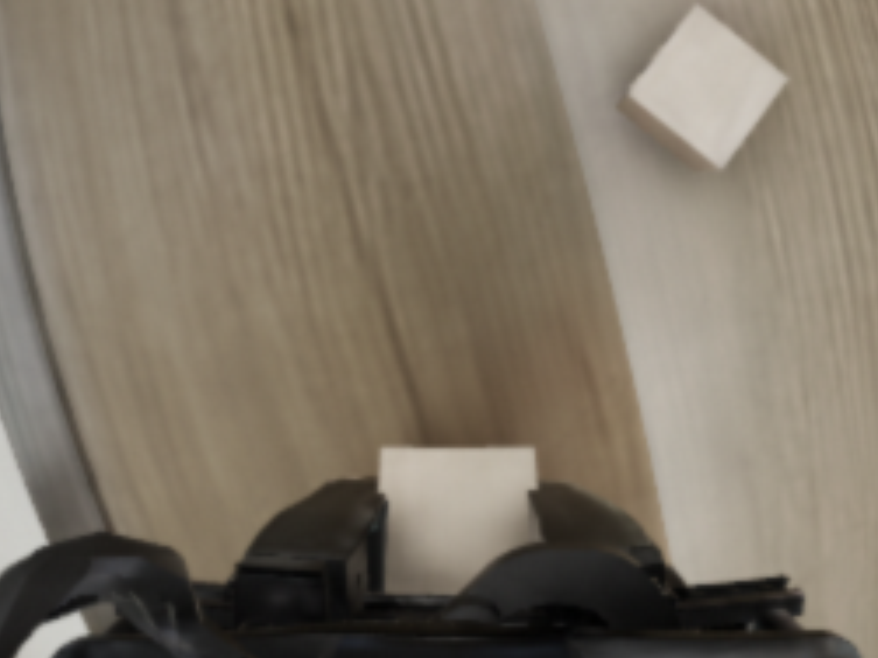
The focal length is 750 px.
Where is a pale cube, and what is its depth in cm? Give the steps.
Position in the image: (687, 99)
Endpoints: (654, 54), (748, 129)
Apparent span = sqrt((748 - 654)**2 + (129 - 54)**2) = 120 px
Physical span ~ 2.8 cm
Depth = focal length * physical span / apparent span = 750 * 2.8 / 120 = 17.5 cm
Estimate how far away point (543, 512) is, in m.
0.112
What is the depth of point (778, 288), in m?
0.195
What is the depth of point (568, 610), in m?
0.093
